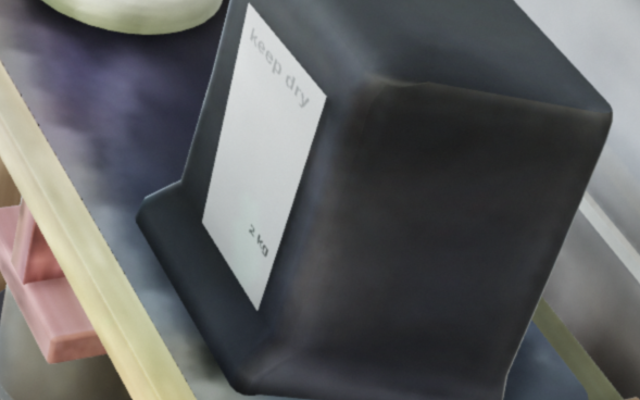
pixel <236, 149> range from camera: 40.1cm
pixel <13, 308> depth estimate: 55.8cm
Euclidean distance pixel <393, 154> to the black box at <349, 208>: 1.7cm
the black box at <349, 208> z distance from camera: 37.0cm
pixel <393, 154> depth estimate: 36.1cm
camera range to pixel <210, 353>: 40.4cm
measured depth of pixel <53, 348>: 45.6cm
